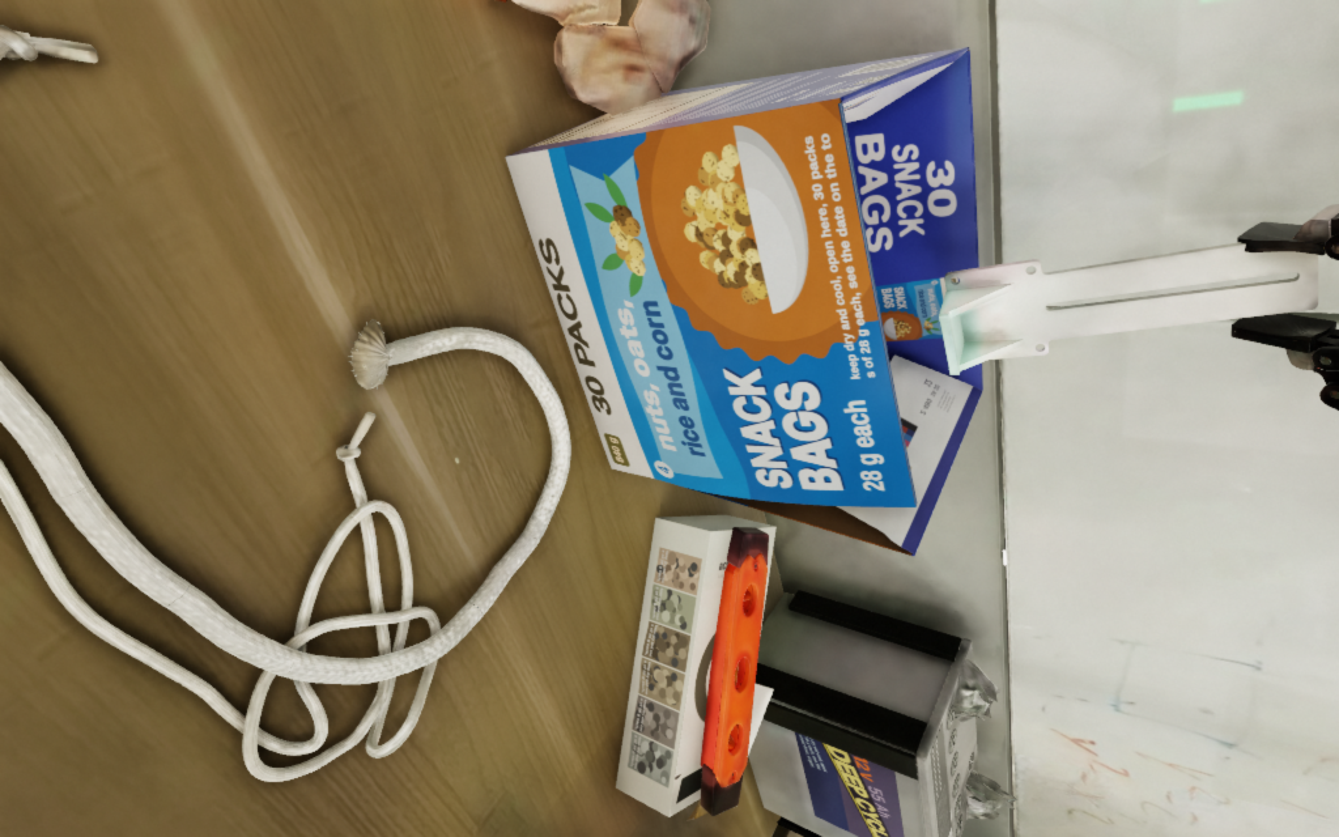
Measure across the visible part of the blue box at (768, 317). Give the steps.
Actual size ≈ 27.7 cm
Edge pixels: (734, 82), (799, 521)
Size in the image = √((799 − 734)² + (521 − 82)²) = 444 px
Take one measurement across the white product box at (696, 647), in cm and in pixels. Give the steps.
Actual size ≈ 24.0 cm
Edge pixels: (672, 814), (716, 515)
Size in the image = √((716 − 672)² + (814 − 515)²) = 302 px
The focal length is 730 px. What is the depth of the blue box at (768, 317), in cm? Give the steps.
Distance from the camera = focal length × actual size ÷ size in the image = 730 × 27.7 ÷ 444 = 45.5 cm
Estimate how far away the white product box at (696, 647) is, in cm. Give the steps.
Distance from the camera = focal length × actual size ÷ size in the image = 730 × 24.0 ÷ 302 = 58.0 cm
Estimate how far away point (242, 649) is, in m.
0.338
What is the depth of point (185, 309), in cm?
32.4
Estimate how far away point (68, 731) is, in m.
0.309
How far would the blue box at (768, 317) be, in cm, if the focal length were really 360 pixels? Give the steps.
Distance from the camera = focal length × actual size ÷ size in the image = 360 × 27.7 ÷ 444 = 22.5 cm
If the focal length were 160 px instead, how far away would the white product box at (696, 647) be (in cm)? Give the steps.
Distance from the camera = focal length × actual size ÷ size in the image = 160 × 24.0 ÷ 302 = 12.7 cm
